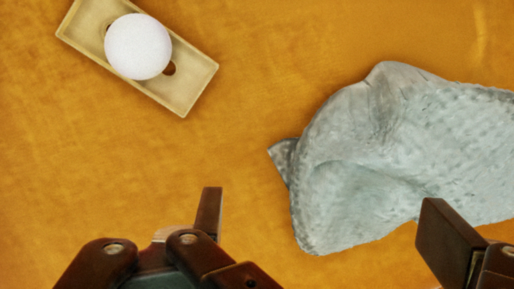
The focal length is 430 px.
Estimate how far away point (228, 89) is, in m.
0.27
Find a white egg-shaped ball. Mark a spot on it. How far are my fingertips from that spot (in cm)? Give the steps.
Where the fingertips would meet: at (315, 207), depth ~ 17.1 cm
White egg-shaped ball: at (132, 56), depth ~ 22.5 cm
Ahead = object depth - fingertip depth = 22.5 - 17.1 = 5.4 cm
Right of the fingertips ~ -8.8 cm
Down from the fingertips ~ -7.1 cm
Straight-line distance = sqrt(ahead**2 + right**2 + down**2) = sqrt(5.4**2 + (-8.8)**2 + (-7.1)**2) = 12.5 cm
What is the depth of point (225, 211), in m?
0.29
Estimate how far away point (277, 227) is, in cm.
30.1
